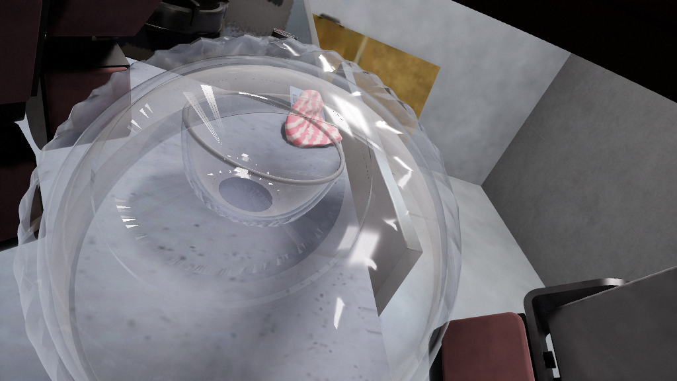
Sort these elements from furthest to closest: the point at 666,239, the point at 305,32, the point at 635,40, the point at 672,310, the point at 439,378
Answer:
1. the point at 666,239
2. the point at 305,32
3. the point at 439,378
4. the point at 672,310
5. the point at 635,40

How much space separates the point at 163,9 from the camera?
0.620 metres

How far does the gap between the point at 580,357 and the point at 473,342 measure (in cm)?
2.3

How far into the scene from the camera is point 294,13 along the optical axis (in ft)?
3.368

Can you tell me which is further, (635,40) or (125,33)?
(125,33)

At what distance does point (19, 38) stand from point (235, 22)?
763 millimetres

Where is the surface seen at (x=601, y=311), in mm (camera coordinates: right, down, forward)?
(60, 28, 105)

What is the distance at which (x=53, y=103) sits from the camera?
131mm

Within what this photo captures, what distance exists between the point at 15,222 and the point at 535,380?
0.439ft

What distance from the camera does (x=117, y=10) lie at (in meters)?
0.119

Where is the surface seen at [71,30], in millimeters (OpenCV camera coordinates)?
(-70, -42, 120)

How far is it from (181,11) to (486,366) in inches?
25.55

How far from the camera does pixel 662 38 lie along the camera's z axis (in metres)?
0.036

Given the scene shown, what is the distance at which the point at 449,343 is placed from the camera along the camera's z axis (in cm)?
11.5

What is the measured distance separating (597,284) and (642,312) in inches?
0.53

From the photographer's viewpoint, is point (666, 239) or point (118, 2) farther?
point (666, 239)

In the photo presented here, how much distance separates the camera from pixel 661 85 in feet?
0.053

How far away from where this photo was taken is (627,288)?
0.341 ft

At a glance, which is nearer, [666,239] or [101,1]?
[101,1]

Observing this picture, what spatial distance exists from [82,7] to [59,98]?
32 mm

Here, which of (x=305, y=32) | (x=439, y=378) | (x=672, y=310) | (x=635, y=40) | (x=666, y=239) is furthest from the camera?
(x=666, y=239)

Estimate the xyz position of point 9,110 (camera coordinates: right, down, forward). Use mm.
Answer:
(-82, -20, 115)

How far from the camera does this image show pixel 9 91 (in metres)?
0.102
